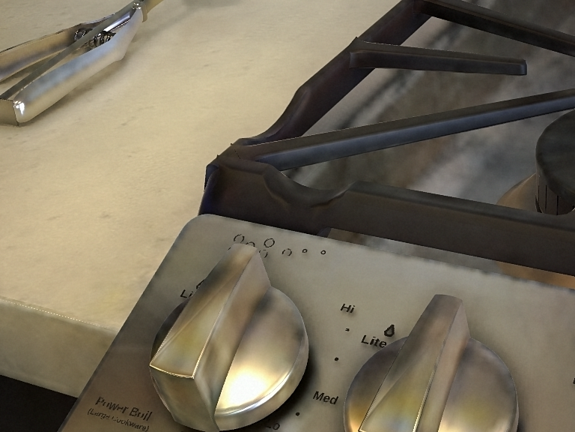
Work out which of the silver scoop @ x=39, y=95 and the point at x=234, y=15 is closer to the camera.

silver scoop @ x=39, y=95

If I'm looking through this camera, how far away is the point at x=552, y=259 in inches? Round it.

16

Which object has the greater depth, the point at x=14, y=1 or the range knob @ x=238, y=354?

point at x=14, y=1

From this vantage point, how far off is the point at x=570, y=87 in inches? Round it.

27

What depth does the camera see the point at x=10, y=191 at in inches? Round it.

22

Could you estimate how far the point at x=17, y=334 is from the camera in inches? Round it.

19

